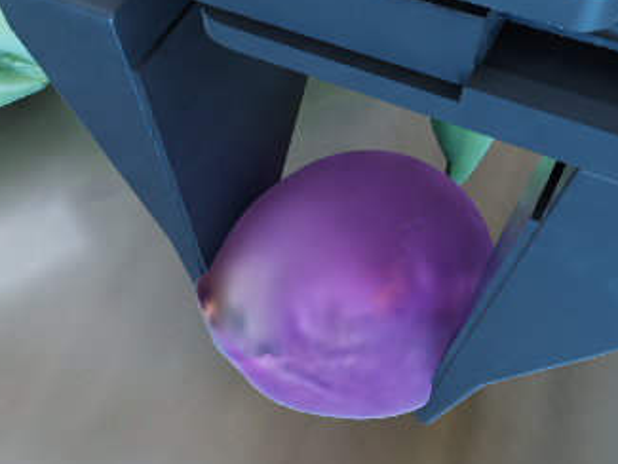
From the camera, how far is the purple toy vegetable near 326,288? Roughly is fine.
Roughly 11 cm.
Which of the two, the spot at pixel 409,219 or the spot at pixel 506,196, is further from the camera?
The spot at pixel 506,196.
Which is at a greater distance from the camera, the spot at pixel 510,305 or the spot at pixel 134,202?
The spot at pixel 134,202.
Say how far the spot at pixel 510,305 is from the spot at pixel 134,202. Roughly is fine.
Roughly 13 cm.
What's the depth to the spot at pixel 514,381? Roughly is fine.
Roughly 18 cm.
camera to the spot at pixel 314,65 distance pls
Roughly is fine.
Roughly 7 cm.
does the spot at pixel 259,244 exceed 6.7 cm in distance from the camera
Yes.
